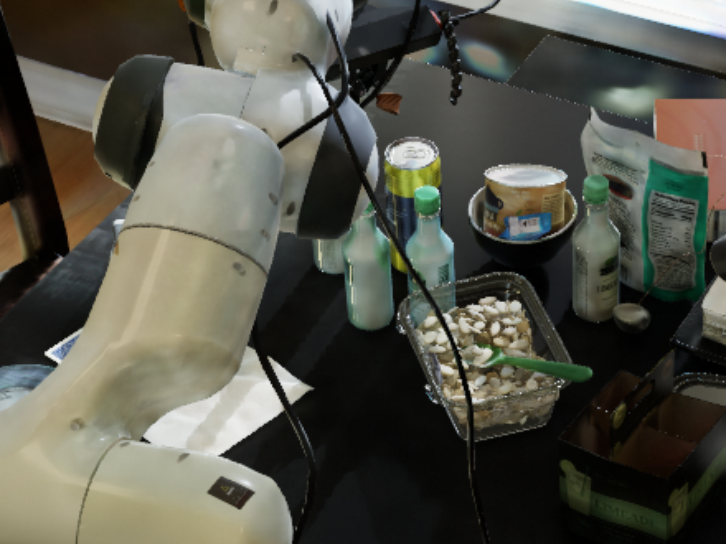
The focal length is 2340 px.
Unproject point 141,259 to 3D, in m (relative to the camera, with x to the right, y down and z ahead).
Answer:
(-0.153, -0.009, 1.618)

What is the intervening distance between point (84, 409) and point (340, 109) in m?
0.324

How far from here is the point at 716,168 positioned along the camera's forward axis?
2.507 m

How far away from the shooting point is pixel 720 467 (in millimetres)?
2151

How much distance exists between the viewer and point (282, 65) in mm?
1777

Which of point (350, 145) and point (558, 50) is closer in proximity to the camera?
point (350, 145)

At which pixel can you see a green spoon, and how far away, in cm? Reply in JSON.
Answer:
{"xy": [538, 366], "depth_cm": 224.8}

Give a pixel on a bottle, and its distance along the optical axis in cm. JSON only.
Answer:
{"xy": [599, 239], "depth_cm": 233.1}

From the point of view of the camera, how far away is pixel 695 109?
2.582 m

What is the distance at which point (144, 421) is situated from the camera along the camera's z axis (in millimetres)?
1651

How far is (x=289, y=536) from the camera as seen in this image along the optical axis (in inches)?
61.96

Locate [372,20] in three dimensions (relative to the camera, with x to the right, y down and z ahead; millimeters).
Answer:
(9, -239, 2218)

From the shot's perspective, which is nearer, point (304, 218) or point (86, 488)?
point (86, 488)

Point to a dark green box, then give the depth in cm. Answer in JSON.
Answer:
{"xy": [647, 505], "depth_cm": 208.5}

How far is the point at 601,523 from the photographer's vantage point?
2132mm

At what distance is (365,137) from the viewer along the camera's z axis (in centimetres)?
175.7

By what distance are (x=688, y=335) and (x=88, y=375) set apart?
2.896 feet

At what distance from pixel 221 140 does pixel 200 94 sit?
0.101 metres

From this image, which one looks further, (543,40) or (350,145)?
(543,40)

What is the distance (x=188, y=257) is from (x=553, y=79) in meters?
1.686
